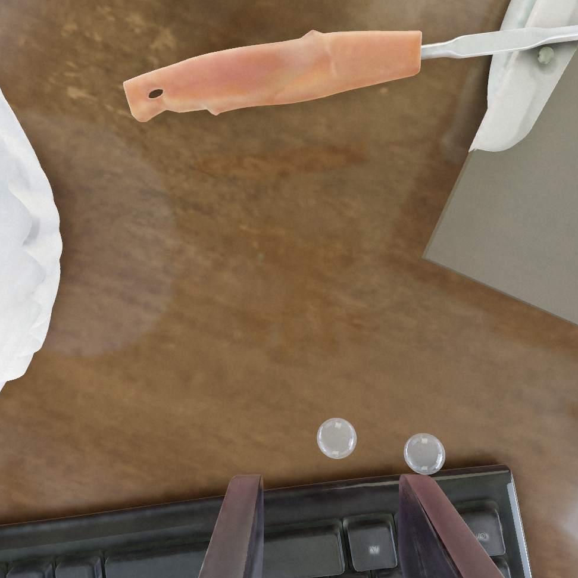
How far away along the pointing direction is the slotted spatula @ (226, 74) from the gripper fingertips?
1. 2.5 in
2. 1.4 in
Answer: 2
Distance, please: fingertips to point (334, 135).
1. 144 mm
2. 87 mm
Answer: 1
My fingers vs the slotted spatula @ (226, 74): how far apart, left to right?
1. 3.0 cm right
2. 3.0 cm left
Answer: 2
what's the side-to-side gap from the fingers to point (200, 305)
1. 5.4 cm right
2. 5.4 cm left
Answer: 2
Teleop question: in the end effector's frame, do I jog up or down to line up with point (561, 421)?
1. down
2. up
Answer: 1
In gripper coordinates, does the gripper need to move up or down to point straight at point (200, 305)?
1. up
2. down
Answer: 1
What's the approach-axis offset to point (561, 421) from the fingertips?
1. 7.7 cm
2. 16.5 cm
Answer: 1
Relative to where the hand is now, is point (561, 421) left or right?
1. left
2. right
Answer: 2
